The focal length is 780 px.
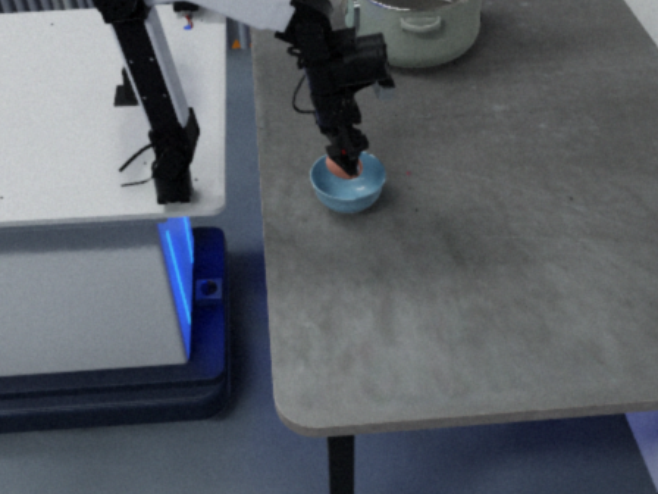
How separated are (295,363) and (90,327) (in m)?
0.75

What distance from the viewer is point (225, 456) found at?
70.28 inches

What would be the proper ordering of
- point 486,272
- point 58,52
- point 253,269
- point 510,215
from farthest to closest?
point 253,269
point 58,52
point 510,215
point 486,272

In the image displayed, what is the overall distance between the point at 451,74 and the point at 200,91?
47.7 centimetres

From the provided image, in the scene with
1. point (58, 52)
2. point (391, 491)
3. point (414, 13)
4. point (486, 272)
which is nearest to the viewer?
point (486, 272)

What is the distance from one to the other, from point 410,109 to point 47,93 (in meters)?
0.69

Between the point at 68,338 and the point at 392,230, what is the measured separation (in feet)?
2.72

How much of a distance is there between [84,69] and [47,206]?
1.307 feet

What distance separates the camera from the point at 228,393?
71.37 inches

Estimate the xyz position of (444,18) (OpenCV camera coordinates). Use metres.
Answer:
(0.205, -0.410, 1.422)

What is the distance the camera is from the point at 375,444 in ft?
5.92

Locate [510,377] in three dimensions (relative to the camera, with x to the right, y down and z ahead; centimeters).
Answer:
(23.2, 16.8, 103.2)

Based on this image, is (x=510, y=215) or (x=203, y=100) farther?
(x=203, y=100)

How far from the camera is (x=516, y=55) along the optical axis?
153.6 centimetres

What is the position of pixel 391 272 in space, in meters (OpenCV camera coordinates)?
(0.090, 0.038, 1.159)

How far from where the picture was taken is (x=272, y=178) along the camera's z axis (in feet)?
4.29

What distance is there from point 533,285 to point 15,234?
92.6 cm

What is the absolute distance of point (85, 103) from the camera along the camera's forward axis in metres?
1.45

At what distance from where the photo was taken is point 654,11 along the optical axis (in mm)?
1548

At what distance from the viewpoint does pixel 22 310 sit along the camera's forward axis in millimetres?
1580

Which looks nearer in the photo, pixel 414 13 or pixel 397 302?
pixel 397 302

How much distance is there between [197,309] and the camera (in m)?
1.88
